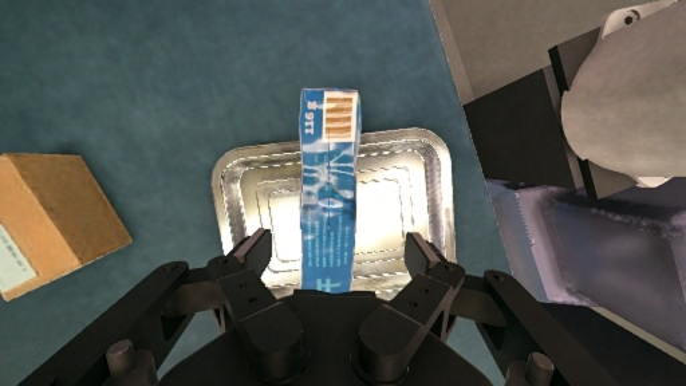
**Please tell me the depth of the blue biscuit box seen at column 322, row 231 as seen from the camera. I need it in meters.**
0.205 meters.

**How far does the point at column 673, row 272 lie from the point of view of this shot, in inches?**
10.5 inches.

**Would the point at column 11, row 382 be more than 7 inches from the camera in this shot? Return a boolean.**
True

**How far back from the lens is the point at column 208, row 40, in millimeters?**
240 millimeters.

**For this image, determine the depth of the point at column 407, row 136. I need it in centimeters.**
23.2 centimeters.

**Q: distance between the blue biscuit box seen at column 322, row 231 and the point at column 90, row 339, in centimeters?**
15.1 centimeters.

